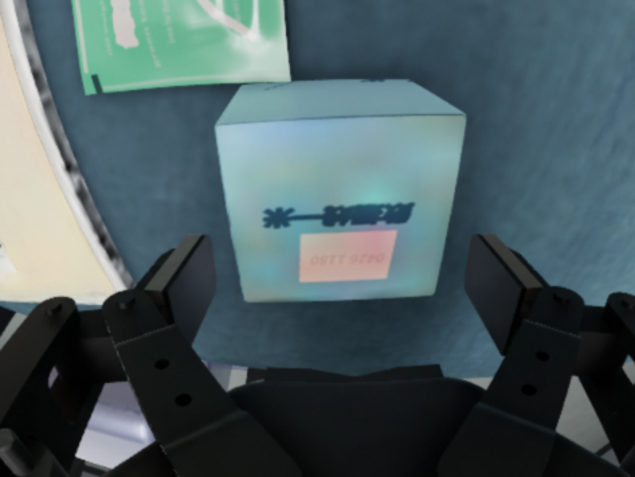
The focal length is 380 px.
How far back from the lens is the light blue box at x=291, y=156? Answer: 4.3in from the camera.
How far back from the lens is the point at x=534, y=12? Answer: 5.1in from the camera.
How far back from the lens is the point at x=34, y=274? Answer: 8.5in from the camera.
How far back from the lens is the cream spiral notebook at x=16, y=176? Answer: 6.7in from the camera.
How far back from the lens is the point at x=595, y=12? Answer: 4.9in from the camera.
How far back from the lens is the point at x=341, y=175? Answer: 4.4in from the camera.
